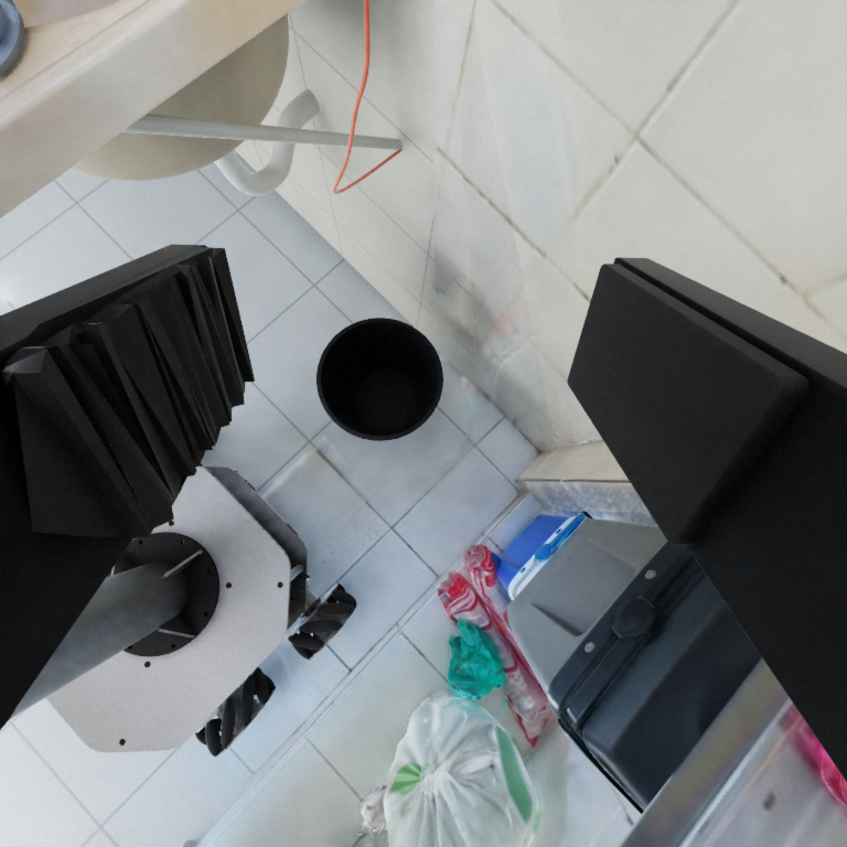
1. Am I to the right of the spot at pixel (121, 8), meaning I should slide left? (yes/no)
yes
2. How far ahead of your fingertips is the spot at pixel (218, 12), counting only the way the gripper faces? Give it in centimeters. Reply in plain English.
Depth-wise, along the approach, the spot at pixel (218, 12) lies in front of the fingers by 37.6cm.
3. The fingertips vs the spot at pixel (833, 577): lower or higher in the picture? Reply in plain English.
The fingertips are higher in the picture.
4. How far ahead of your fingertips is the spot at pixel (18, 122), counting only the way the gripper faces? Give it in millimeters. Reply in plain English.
Projected onto the approach axis, the distance from the fingertips to the spot at pixel (18, 122) comes to 278mm.
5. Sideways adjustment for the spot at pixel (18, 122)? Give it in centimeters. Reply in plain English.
The lateral move that lines the hand up with the spot at pixel (18, 122) is 28.0cm left.
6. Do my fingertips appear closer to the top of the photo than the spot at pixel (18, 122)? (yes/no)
No.
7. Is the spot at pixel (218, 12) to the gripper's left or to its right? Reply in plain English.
To bring the tool in line with the spot at pixel (218, 12), nudge it left.
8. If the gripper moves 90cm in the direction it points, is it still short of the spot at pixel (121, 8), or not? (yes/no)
no
